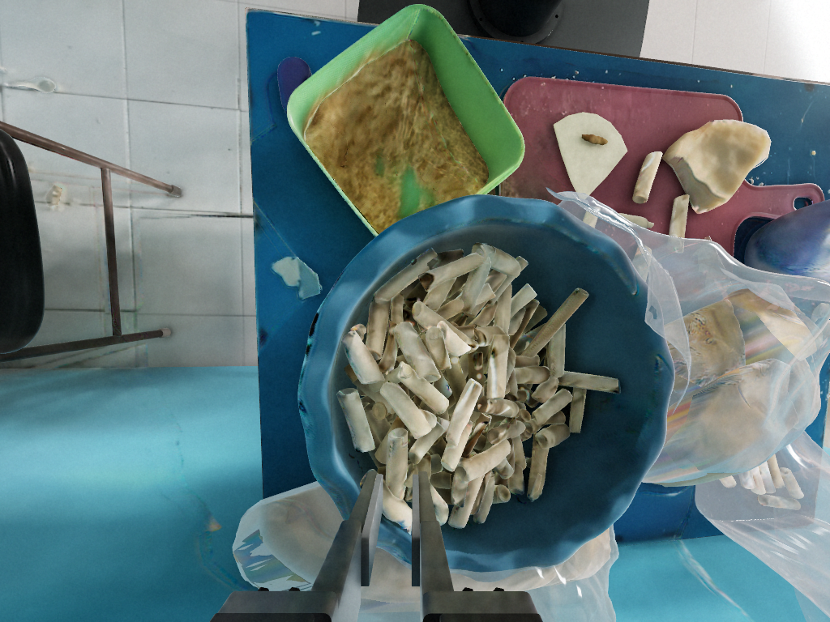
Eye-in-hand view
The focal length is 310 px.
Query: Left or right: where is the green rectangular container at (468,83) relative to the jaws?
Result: Right
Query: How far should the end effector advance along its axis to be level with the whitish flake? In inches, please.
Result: 3.8 inches
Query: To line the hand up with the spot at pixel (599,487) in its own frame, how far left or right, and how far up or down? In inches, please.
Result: 5.5 inches to the right; 1.2 inches down
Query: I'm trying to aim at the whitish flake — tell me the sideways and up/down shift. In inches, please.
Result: 3.1 inches to the left; 4.6 inches up
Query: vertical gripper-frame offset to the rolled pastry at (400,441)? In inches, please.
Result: 0.7 inches up
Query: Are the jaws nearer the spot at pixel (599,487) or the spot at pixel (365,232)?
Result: The spot at pixel (599,487)
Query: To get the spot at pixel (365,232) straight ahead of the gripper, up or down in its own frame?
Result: Up
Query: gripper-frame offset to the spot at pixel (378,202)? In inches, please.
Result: 0.8 inches to the left; 7.3 inches up; 3.6 inches forward
